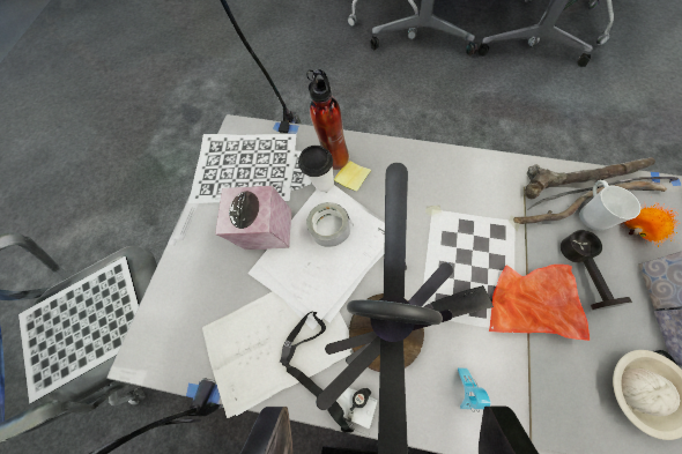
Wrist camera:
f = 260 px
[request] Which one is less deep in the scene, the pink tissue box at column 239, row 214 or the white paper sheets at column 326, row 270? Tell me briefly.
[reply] The pink tissue box is in front.
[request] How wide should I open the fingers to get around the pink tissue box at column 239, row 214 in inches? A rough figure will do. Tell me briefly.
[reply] That'd be about 6 inches.
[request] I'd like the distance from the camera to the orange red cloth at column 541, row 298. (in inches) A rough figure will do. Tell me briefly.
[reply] That's 23 inches.
